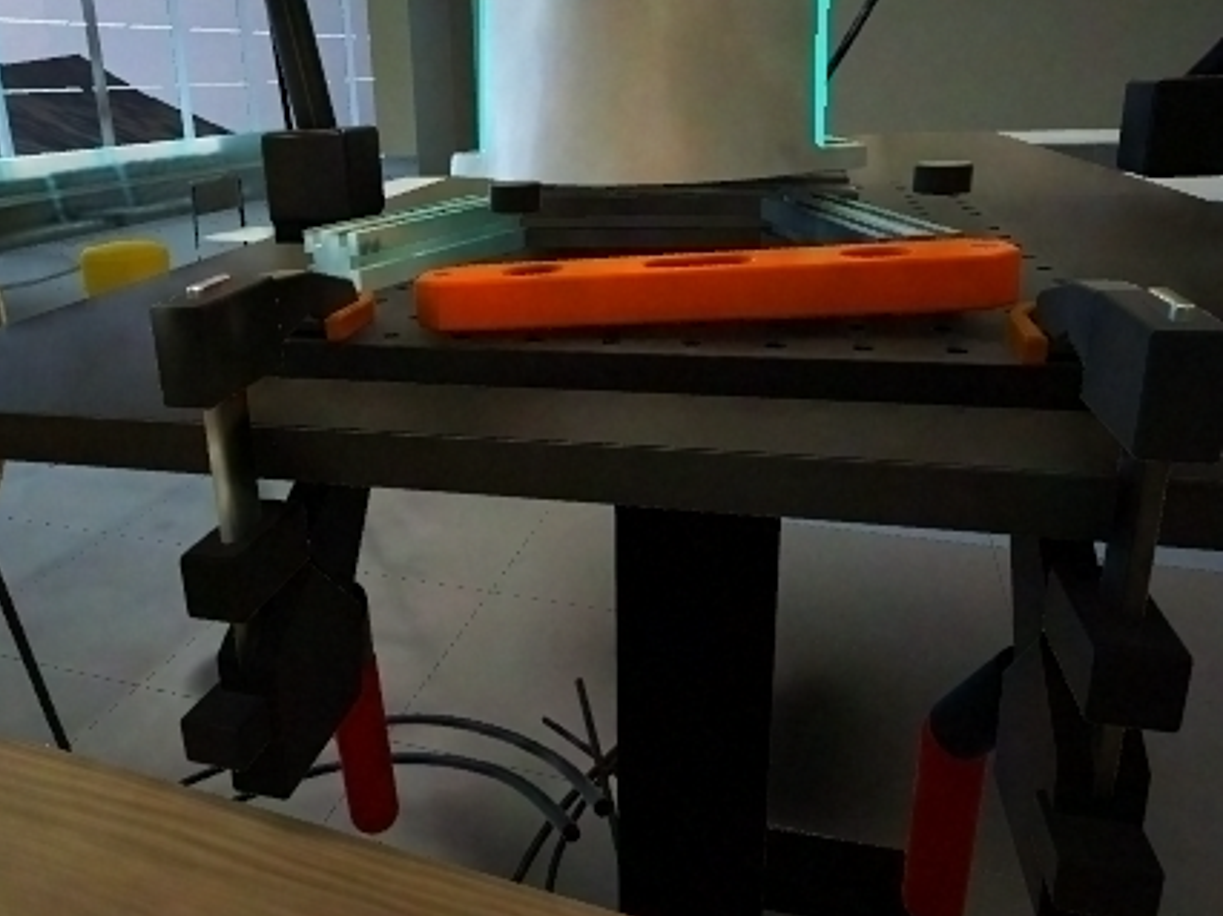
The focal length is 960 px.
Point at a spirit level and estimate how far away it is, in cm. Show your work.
Location: (851, 271)
Opposite edges: (416, 297), (1018, 273)
Span in pixels = √((1018 − 416)² + (297 − 273)²) = 602 px
Physical span ≈ 18.6 cm
Depth = focal length × physical span ÷ span in pixels = 960 × 18.6 ÷ 602 = 29.7 cm
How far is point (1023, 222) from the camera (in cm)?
56.7
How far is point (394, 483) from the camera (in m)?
0.282
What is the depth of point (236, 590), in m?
0.274
